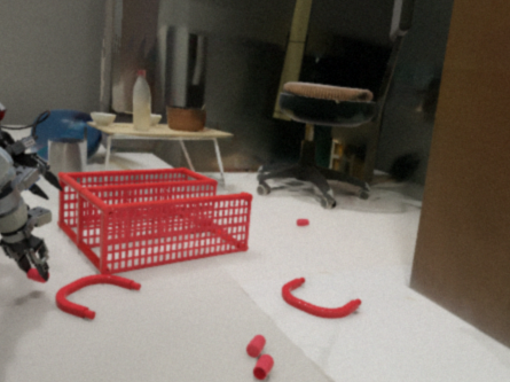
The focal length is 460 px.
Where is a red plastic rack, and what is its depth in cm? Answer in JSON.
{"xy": [148, 207], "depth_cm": 116.6}
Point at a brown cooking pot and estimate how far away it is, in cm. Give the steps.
Position in the image: (185, 124)
Edge pixels: (167, 119), (206, 118)
Apparent size = √((206 − 167)² + (119 − 118)²) = 39 px
Actual size ≈ 17.4 cm
Distance = focal length × actual size ÷ apparent size = 460 × 17.4 ÷ 39 = 205.2 cm
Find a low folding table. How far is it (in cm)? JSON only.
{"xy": [171, 134], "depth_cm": 191.3}
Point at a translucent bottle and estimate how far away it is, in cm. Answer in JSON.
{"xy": [139, 91], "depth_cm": 185.2}
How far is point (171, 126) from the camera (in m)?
2.06
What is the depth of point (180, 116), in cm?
202.3
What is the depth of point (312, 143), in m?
2.18
